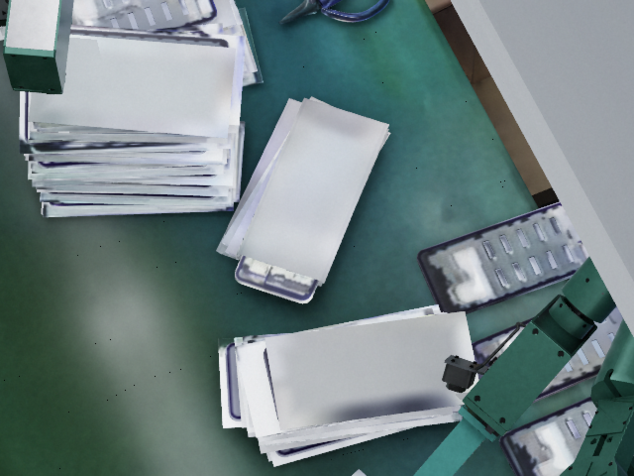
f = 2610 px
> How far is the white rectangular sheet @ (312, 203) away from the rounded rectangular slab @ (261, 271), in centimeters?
8 cm
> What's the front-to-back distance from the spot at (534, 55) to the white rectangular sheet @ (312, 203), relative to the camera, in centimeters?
139 cm
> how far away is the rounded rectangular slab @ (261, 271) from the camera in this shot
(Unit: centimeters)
243 cm
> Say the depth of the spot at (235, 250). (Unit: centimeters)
246 cm
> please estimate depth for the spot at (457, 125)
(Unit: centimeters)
253 cm
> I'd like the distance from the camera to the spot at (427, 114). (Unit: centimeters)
254 cm
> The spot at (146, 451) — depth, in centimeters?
239 cm
